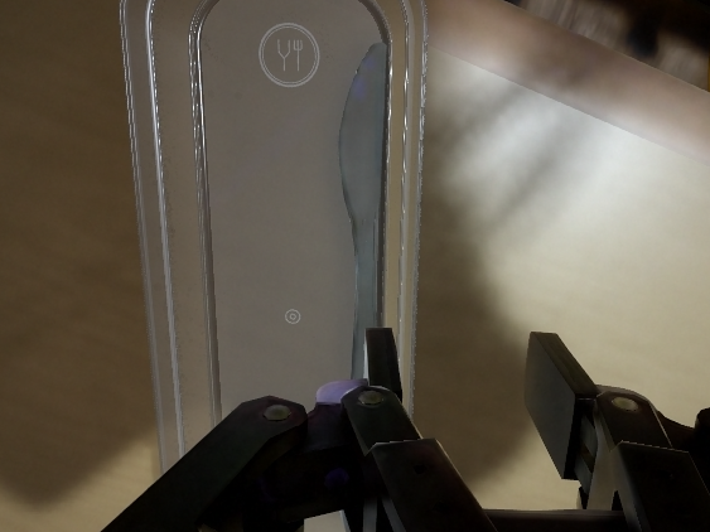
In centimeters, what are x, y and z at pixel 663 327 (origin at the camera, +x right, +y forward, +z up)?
(12.6, 24.5, -2.5)

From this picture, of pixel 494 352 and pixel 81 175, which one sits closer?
pixel 81 175

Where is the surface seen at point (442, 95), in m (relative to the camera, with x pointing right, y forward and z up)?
(0.031, 0.220, 0.062)

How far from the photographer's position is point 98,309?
0.793ft

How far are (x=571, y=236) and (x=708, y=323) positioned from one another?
0.070 meters

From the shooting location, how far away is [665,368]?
251 millimetres

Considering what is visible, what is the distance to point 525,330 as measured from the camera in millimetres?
245

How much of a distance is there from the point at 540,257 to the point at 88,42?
0.182 m

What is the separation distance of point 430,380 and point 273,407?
14.4cm

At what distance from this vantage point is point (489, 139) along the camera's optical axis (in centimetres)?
22.4

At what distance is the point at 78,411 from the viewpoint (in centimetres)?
25.4

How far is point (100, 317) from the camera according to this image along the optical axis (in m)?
0.242

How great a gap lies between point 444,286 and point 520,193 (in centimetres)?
4.6

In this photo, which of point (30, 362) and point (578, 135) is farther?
point (30, 362)

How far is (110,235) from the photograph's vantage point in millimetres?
233

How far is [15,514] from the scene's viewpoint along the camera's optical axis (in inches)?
10.53

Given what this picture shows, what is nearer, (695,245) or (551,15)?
(695,245)

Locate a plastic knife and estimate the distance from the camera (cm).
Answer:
(353, 168), 21.8 cm
